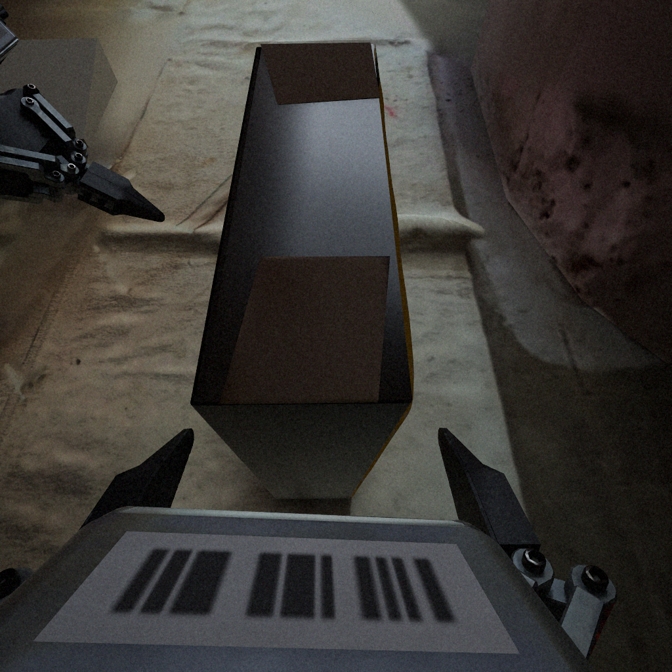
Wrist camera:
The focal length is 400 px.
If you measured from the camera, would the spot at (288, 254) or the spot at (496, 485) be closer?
The spot at (496, 485) is closest.
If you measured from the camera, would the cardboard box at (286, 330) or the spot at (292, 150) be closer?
Going with the cardboard box at (286, 330).
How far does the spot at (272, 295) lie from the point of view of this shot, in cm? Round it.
Roughly 18 cm from the viewpoint.
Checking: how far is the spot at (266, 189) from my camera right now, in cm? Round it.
Roughly 22 cm.
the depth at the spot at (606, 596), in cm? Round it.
Depth: 9 cm.
